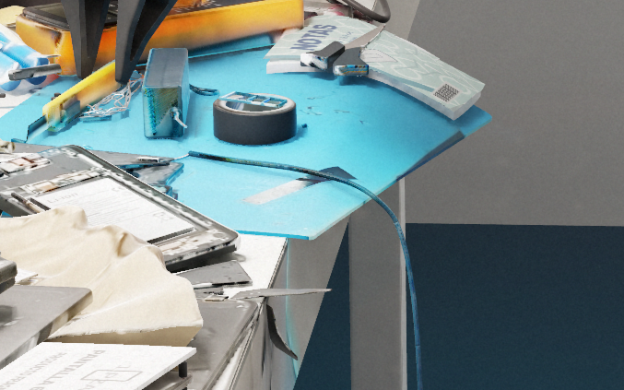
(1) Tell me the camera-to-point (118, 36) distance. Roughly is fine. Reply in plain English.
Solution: Somewhere near 2.3 meters.
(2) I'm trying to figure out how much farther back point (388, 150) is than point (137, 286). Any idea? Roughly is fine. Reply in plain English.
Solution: Point (388, 150) sits 0.4 meters further back.
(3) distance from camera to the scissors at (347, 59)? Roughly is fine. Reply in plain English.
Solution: I'd estimate 2.3 meters.
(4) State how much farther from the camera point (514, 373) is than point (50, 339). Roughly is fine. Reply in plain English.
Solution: Something like 2.2 meters.
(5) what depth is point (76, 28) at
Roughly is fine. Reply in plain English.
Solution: Around 2.3 meters.
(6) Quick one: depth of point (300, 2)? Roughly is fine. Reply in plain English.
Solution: Around 2.4 meters.
